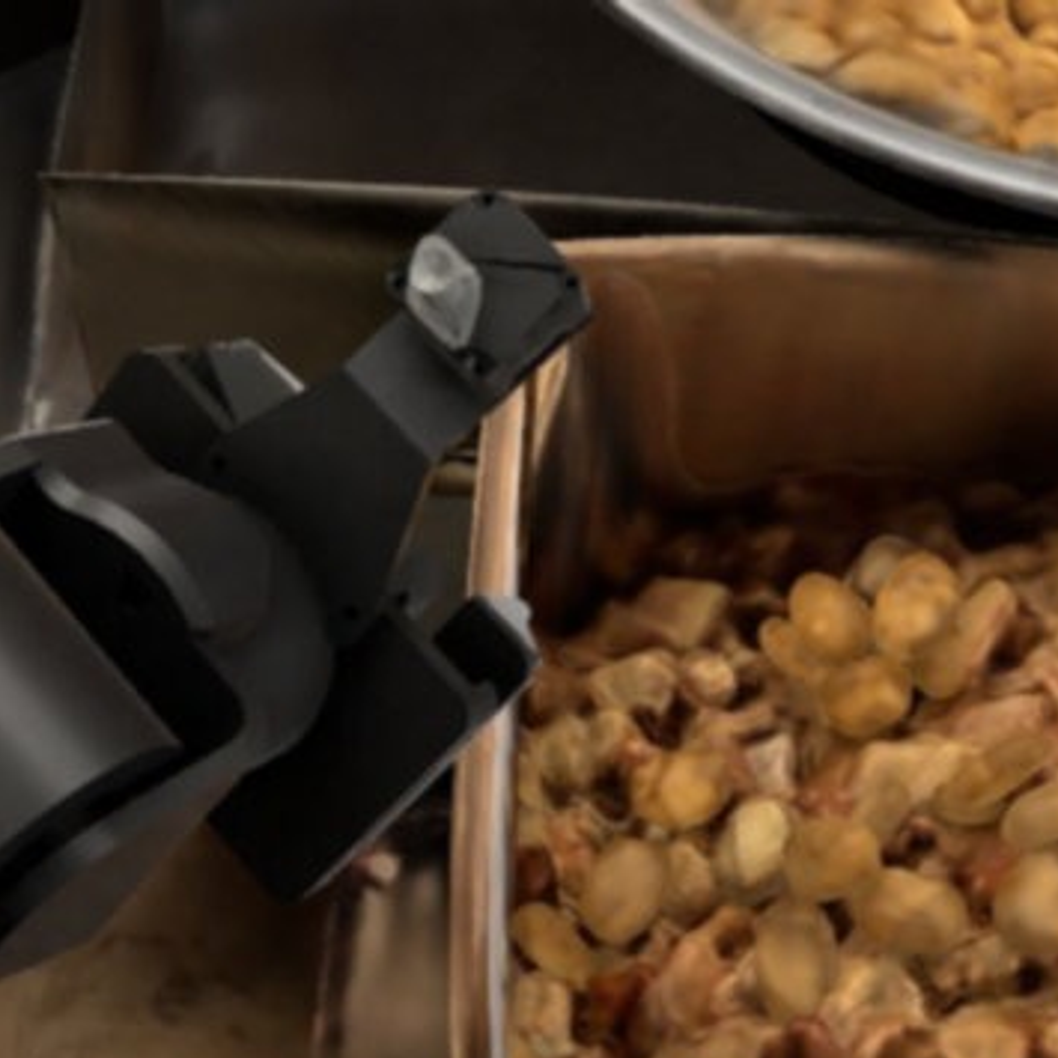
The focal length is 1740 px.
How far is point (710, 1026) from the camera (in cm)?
54.1
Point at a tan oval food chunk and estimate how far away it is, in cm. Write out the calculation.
Pixel: (743, 871)
Edges: (741, 893), (771, 798)
Span in pixels = √((771 - 741)² + (893 - 798)²) = 100 px
Physical span ≈ 3.2 cm
Depth = focal length × physical span / span in pixels = 1740 × 3.2 / 100 = 55.7 cm
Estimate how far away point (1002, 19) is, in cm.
55.3
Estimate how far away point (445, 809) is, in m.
0.94
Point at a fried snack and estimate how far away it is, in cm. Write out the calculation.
Pixel: (636, 895)
Edges: (600, 938), (648, 843)
Span in pixels = √((648 - 600)² + (938 - 843)²) = 106 px
Physical span ≈ 3.4 cm
Depth = focal length × physical span / span in pixels = 1740 × 3.4 / 106 = 55.8 cm
